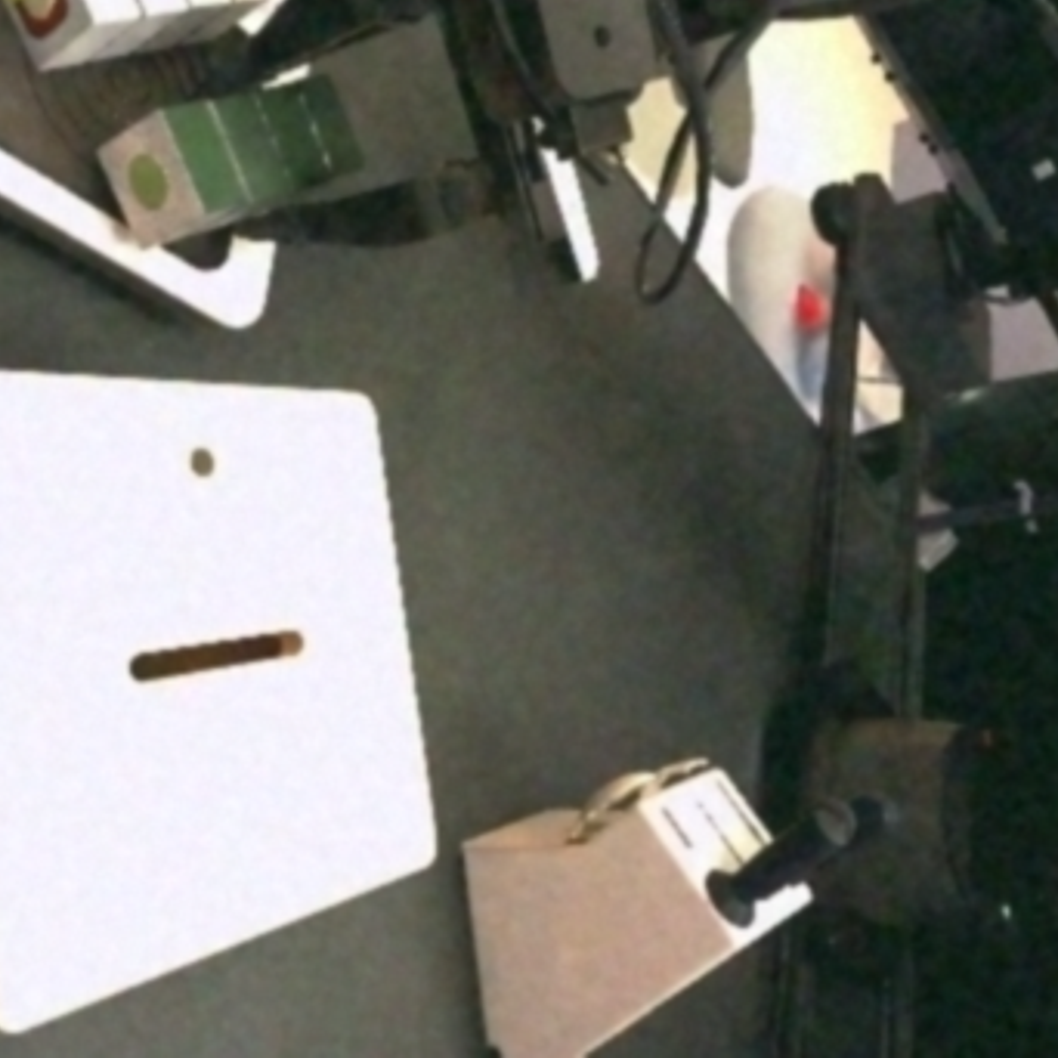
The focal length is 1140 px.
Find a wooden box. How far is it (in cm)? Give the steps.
Location: (10, 765)
Edges: (68, 375), (120, 992)
Size in pixels = sqrt((120 - 68)^2 + (992 - 375)^2) = 619 px
True size ≈ 14.9 cm
Distance from the camera = focal length * true size / size in pixels = 1140 * 14.9 / 619 = 27.4 cm
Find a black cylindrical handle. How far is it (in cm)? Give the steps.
Location: (731, 901)
Edges: (717, 909), (828, 814)
Size in pixels = sqrt((828 - 717)^2 + (909 - 814)^2) = 146 px
True size ≈ 5.7 cm
Distance from the camera = focal length * true size / size in pixels = 1140 * 5.7 / 146 = 44.5 cm
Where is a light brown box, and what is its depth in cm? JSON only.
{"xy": [546, 991], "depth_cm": 48.7}
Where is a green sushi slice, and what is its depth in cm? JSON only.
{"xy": [283, 122], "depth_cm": 39.9}
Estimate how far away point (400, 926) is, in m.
0.491
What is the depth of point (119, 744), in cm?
27.9
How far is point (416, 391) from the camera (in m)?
0.558
